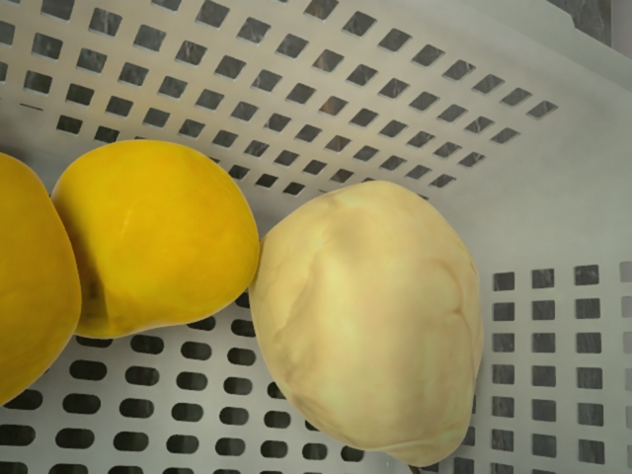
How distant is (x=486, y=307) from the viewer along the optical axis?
0.209 metres

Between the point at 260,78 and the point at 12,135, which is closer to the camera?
the point at 12,135

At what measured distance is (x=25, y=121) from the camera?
0.548ft

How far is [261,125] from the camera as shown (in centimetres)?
17.3

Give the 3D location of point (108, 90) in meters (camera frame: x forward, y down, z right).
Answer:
(0.158, -0.039, -0.055)

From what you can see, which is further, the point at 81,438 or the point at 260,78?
the point at 260,78

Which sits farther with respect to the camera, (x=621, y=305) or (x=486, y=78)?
(x=486, y=78)

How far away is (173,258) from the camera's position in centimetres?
14.2

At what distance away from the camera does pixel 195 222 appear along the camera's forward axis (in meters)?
0.144

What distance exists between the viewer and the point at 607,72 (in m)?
0.159

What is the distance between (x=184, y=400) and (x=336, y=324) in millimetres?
67

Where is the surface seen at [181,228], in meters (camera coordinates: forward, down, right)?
(0.143, -0.002, -0.032)

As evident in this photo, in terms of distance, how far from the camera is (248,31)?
23.4 centimetres

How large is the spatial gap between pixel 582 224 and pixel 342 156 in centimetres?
7.9

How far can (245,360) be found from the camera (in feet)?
0.689

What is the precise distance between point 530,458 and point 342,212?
0.099 m

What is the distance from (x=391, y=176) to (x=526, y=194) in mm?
45

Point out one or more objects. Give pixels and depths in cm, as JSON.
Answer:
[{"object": "yellow lemon", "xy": [148, 266], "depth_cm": 14.2}, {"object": "cream-colored vegetable", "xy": [375, 331], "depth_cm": 14.9}, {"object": "white plastic basket", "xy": [530, 44], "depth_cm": 14.8}]
